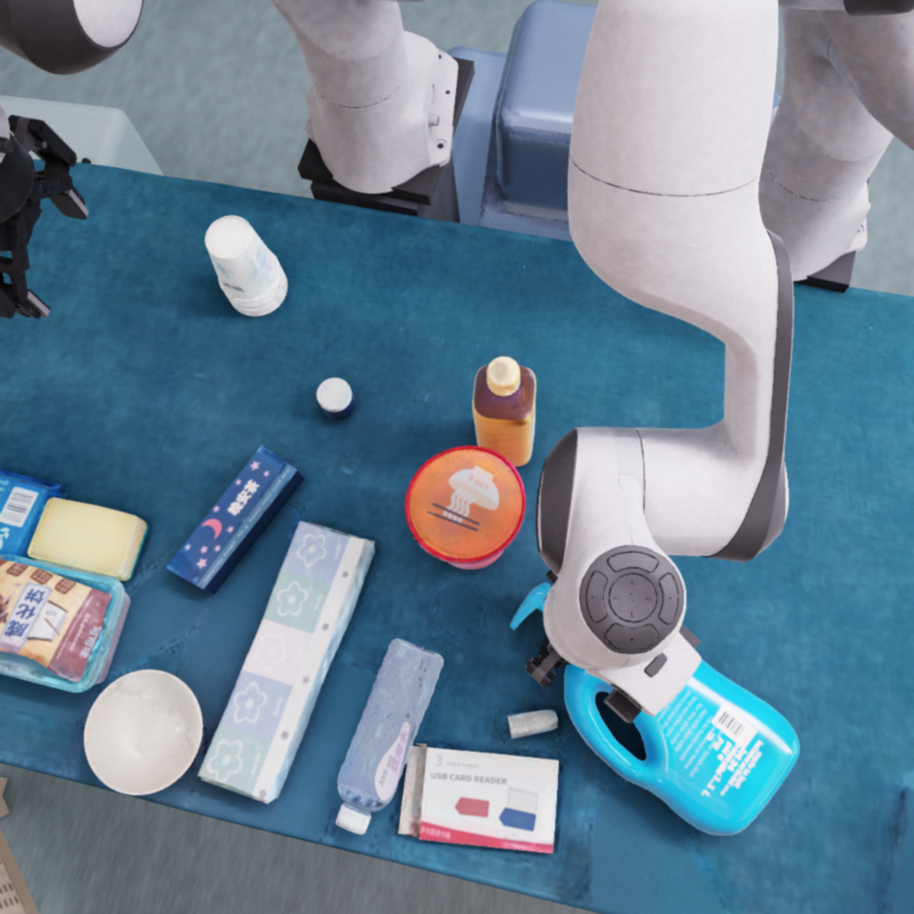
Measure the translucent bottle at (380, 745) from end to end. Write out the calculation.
Actual span ≈ 16.8 cm
Opposite edges: (355, 812), (419, 646)
Span in pixels = √((419 − 355)² + (812 − 646)²) = 178 px
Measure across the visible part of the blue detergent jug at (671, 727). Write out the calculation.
Actual span ≈ 13.3 cm
Opposite edges: (633, 783), (713, 668)
Span in pixels = √((713 − 633)² + (783 − 668)²) = 140 px
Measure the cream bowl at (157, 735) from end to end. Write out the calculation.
Actual span ≈ 11.7 cm
Opposite edges: (102, 691), (183, 772)
Span in pixels = √((183 − 102)² + (772 − 691)²) = 115 px
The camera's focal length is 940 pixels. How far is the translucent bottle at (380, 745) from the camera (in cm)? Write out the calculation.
Depth = focal length × actual span ÷ span in pixels = 940 × 16.8 ÷ 178 = 88.7 cm
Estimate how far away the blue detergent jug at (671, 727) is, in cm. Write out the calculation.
Depth = focal length × actual span ÷ span in pixels = 940 × 13.3 ÷ 140 = 89.3 cm
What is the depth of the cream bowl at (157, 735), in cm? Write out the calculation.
Depth = focal length × actual span ÷ span in pixels = 940 × 11.7 ÷ 115 = 95.6 cm
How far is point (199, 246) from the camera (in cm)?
115.5
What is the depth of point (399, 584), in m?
1.01
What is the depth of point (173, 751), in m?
0.97
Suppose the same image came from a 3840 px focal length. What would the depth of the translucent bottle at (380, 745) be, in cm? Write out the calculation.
Depth = focal length × actual span ÷ span in pixels = 3840 × 16.8 ÷ 178 = 362.4 cm
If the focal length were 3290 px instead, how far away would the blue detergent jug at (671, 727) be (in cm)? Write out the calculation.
Depth = focal length × actual span ÷ span in pixels = 3290 × 13.3 ÷ 140 = 312.6 cm
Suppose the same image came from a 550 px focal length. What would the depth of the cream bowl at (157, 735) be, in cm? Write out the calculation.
Depth = focal length × actual span ÷ span in pixels = 550 × 11.7 ÷ 115 = 56.0 cm
